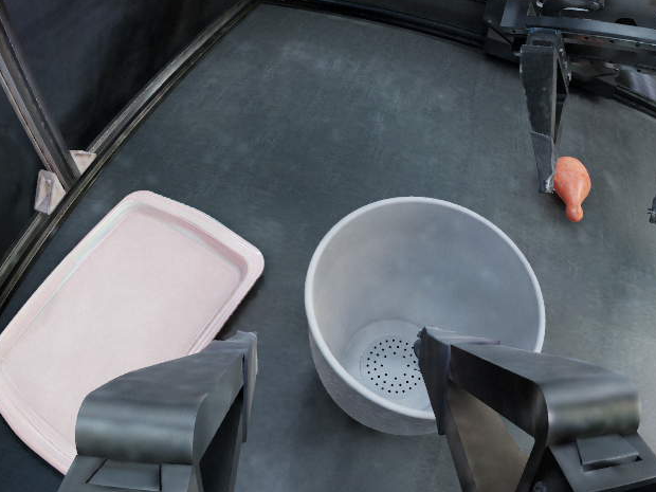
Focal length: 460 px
depth reading for pixel [39, 196] ... 35.3 cm.
3D distance between pixel [232, 225] and pixel [146, 378] ... 30.2 cm.
pixel [6, 37] range from camera ... 24.7 cm.
pixel [20, 220] depth from viewpoint ... 35.6 cm.
